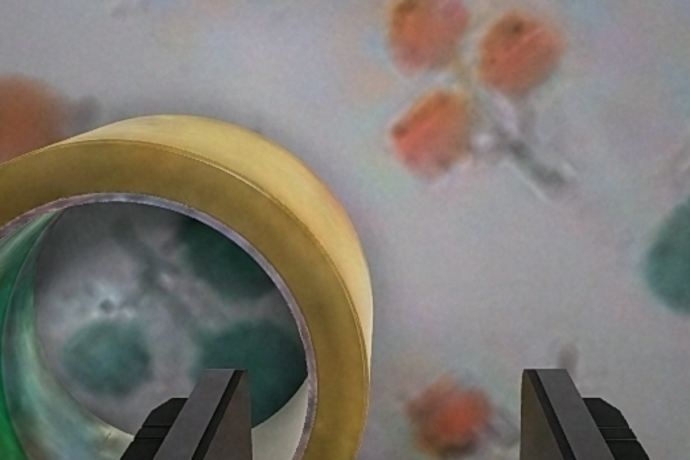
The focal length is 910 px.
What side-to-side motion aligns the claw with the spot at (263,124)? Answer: Left by 3.2 cm
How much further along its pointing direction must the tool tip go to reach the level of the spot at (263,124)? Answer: 9.0 cm
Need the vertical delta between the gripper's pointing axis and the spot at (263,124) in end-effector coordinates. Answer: Up by 4.1 cm
